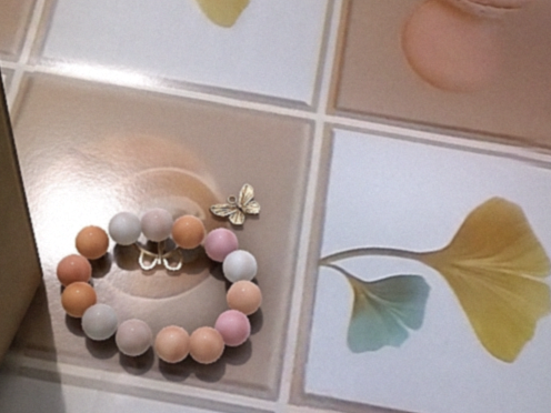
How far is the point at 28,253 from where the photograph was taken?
0.728ft

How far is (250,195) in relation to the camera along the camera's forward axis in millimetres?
263

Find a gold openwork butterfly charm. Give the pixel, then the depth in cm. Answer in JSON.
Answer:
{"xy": [161, 257], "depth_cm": 24.8}

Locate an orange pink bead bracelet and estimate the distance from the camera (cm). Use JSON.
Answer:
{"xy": [220, 248], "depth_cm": 24.3}

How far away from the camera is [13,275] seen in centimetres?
21.5

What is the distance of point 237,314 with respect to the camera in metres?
0.233

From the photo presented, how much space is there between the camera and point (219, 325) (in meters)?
0.232

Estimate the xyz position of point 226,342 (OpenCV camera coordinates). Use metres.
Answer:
(-0.014, 0.038, 0.232)

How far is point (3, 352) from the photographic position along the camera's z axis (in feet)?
0.742

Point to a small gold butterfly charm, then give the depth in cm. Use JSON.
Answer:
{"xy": [238, 221], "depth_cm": 25.8}

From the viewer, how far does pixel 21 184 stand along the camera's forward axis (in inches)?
7.89

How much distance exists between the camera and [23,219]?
0.688ft
